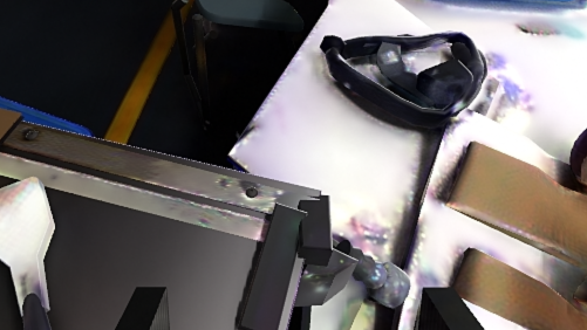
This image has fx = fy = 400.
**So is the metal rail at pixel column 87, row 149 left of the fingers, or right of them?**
Left

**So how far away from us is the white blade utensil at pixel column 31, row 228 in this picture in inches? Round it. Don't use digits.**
Ten inches

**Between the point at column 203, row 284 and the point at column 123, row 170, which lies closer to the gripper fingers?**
The point at column 203, row 284

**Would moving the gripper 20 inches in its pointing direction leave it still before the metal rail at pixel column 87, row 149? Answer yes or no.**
No

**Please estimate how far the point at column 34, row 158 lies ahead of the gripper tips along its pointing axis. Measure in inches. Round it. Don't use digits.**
Eight inches

